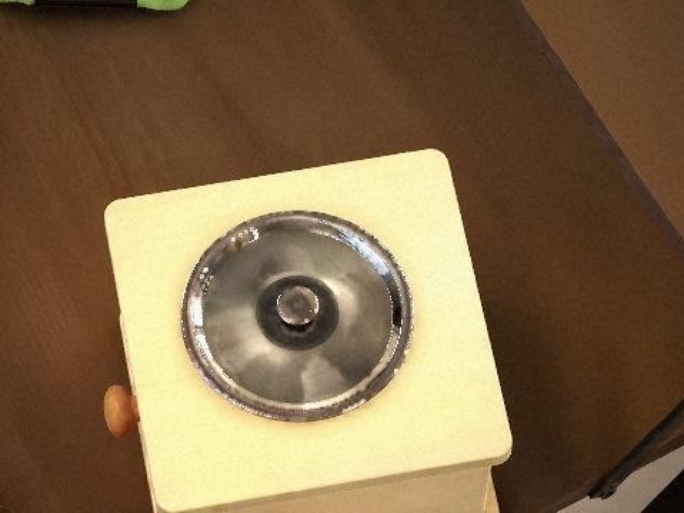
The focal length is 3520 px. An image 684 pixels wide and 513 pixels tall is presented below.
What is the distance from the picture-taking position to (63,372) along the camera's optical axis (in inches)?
62.80

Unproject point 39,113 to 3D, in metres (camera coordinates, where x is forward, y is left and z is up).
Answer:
(1.655, 0.143, 0.067)

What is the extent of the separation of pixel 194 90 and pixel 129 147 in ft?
0.142

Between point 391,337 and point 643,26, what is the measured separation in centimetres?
18.1

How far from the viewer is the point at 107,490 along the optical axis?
1569 millimetres

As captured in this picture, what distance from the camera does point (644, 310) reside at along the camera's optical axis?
161.4 centimetres

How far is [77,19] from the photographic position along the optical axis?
1678mm

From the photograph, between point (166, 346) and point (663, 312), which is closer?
point (166, 346)

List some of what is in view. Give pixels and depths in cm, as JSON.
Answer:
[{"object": "silver pot lid", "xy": [280, 343], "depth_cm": 147.7}, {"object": "wooden box", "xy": [390, 457], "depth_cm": 145.8}]

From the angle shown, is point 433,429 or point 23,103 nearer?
point 433,429

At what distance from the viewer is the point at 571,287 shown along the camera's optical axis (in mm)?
1618

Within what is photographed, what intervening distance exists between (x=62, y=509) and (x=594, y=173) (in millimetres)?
297

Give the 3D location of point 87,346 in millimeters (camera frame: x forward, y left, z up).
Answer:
(1601, 116, -41)

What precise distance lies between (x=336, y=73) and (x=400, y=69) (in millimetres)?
31

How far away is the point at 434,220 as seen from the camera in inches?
59.37

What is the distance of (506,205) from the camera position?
163.7 centimetres

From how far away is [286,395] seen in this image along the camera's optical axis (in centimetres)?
147.0
